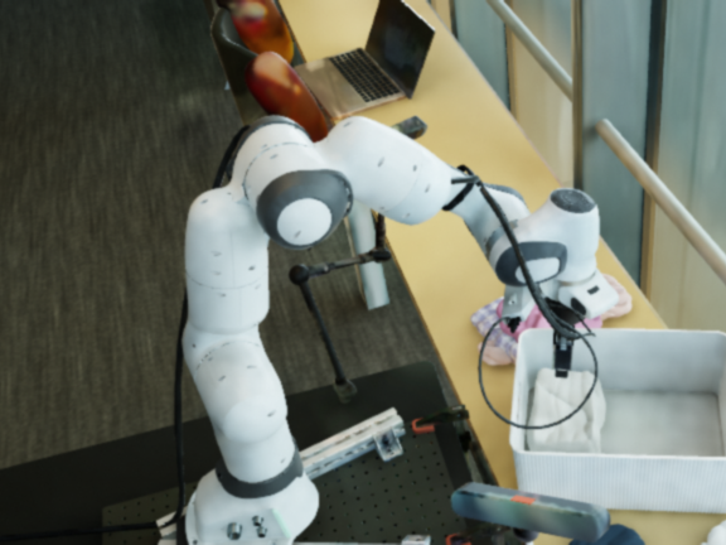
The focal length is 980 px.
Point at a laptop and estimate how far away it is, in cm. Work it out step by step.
Location: (403, 41)
Opposite edges: (321, 107), (428, 24)
Apparent size = sqrt((428 - 321)**2 + (107 - 24)**2) = 135 px
True size ~ 38.0 cm
Distance from the camera = focal length * true size / apparent size = 980 * 38.0 / 135 = 275.9 cm
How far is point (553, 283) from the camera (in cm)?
153.7
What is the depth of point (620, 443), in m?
1.786
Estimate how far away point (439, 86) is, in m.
2.806
